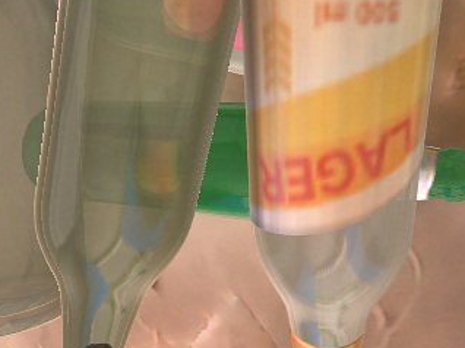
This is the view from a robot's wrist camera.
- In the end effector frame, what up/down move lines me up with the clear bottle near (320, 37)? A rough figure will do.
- 0.07 m up
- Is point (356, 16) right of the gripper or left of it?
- right
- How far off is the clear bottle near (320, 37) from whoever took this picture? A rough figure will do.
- 0.12 m
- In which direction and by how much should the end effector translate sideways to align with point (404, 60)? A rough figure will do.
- 0.03 m right
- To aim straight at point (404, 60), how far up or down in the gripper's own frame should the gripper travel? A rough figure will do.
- 0.06 m up
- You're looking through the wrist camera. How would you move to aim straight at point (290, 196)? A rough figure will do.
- 0.01 m left and 0.01 m up
